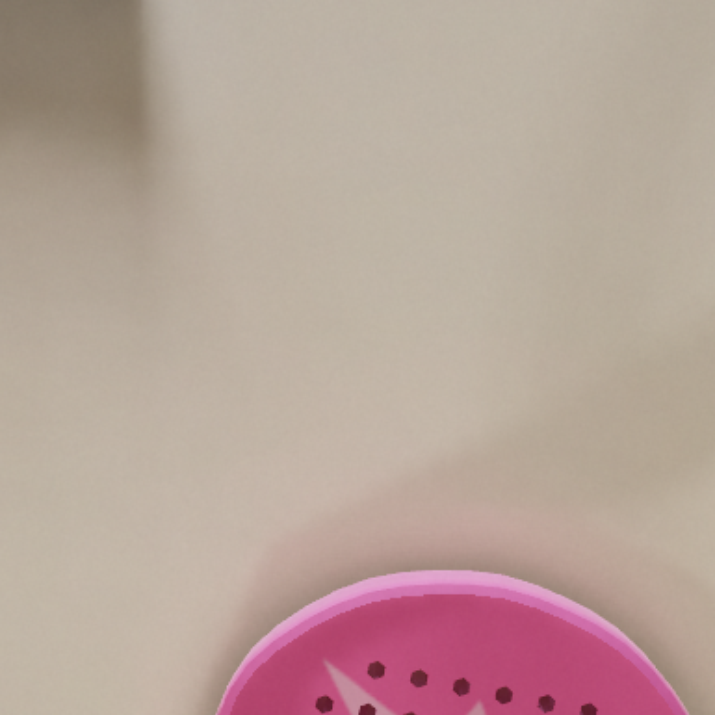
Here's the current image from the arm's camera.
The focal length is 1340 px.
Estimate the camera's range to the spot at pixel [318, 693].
110 millimetres
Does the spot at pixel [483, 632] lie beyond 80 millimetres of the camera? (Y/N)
Y
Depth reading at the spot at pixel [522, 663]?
110 millimetres
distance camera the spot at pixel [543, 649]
110 millimetres
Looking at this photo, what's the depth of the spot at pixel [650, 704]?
109 millimetres
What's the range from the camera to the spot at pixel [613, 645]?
109 millimetres
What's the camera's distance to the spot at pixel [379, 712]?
110 millimetres
